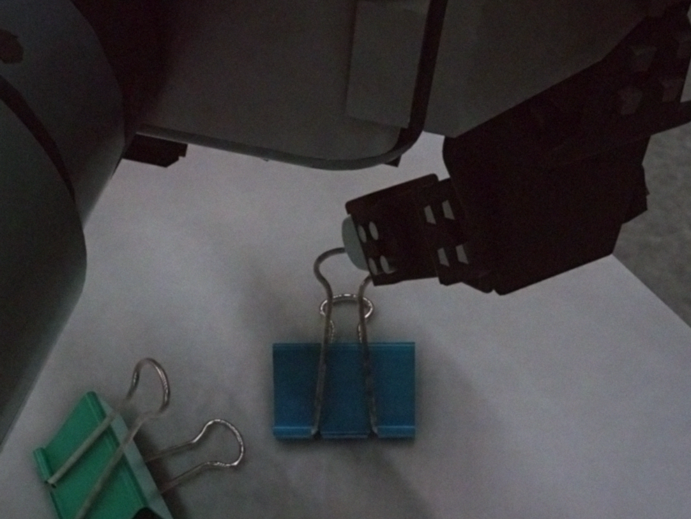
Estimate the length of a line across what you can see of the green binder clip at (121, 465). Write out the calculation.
Physical size ≈ 3.9 cm
Opposite edges: (69, 416), (169, 511)
Size in pixels = √((169 − 69)² + (511 − 416)²) = 138 px
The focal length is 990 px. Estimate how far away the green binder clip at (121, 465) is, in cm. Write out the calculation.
Depth = focal length × physical size ÷ size in pixels = 990 × 3.9 ÷ 138 = 28.0 cm
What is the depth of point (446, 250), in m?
0.17
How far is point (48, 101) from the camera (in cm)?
9.6
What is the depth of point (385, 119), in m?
0.12
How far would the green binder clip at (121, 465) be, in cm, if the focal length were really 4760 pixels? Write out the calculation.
Depth = focal length × physical size ÷ size in pixels = 4760 × 3.9 ÷ 138 = 134.5 cm
